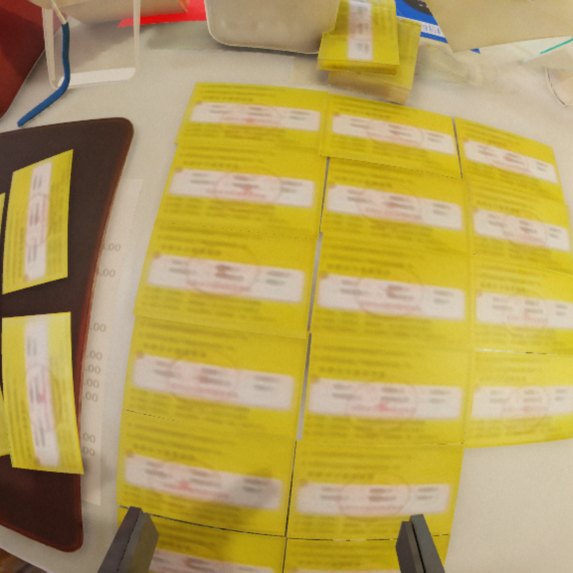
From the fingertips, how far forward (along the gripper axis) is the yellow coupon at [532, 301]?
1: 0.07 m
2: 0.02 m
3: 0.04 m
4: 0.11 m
4: 0.11 m
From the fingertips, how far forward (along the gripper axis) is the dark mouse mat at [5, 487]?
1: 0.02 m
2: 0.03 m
2: 0.03 m
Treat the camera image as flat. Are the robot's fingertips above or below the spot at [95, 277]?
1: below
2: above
1: below
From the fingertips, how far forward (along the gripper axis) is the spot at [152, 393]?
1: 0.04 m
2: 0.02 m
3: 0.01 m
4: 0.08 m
4: 0.08 m
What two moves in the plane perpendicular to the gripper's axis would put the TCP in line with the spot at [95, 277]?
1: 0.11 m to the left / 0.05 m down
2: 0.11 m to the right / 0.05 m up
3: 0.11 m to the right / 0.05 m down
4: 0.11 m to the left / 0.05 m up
4: 0.11 m to the left / 0.05 m up
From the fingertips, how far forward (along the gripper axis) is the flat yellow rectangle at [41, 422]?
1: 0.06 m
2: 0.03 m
1: 0.06 m
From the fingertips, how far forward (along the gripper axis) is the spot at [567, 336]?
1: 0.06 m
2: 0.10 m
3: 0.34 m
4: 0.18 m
2: 0.10 m
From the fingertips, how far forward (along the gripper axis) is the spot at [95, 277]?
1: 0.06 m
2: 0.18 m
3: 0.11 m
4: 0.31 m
3: 0.11 m
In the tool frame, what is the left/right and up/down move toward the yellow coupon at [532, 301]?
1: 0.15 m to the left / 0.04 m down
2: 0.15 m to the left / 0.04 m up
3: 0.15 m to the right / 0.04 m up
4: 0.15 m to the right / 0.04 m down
3: 0.15 m to the right / 0.04 m up
